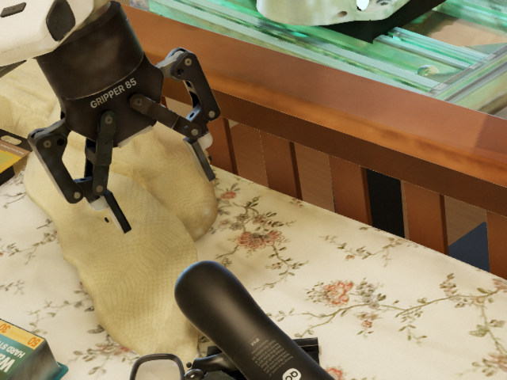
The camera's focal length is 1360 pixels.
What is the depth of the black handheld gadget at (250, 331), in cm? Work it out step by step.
True size ≈ 4.4 cm
Endpoints: (226, 356), (267, 316)
Size in pixels = √((267 − 226)² + (356 − 316)²) = 57 px
Depth = focal length × true size ÷ size in pixels = 1360 × 4.4 ÷ 57 = 105.0 cm
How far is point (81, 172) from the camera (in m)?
1.337
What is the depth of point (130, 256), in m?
1.194
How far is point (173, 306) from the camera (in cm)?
113.8
